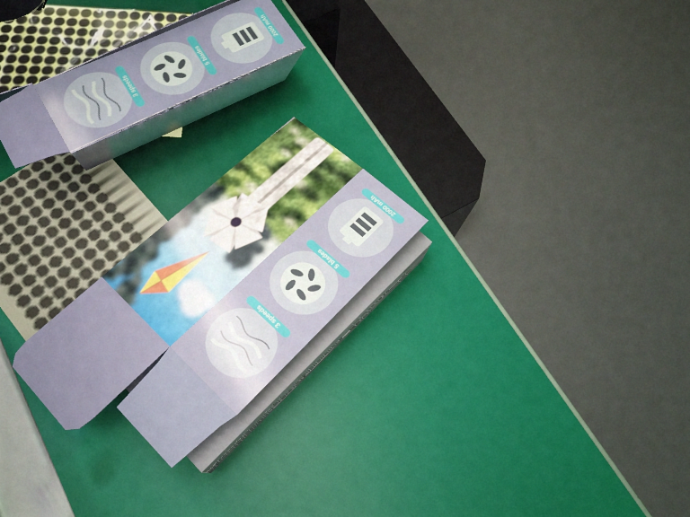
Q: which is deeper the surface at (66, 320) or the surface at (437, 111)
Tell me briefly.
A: The surface at (437, 111) is further.
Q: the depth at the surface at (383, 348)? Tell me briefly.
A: I'd say 17.3 in.
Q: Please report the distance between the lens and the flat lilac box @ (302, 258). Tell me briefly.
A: I'd estimate 15.8 in.
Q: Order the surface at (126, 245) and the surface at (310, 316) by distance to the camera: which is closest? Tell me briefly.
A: The surface at (310, 316), it seems.
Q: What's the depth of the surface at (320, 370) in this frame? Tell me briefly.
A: Approximately 17.0 in.
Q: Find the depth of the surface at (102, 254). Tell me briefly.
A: About 17.7 in from the camera.
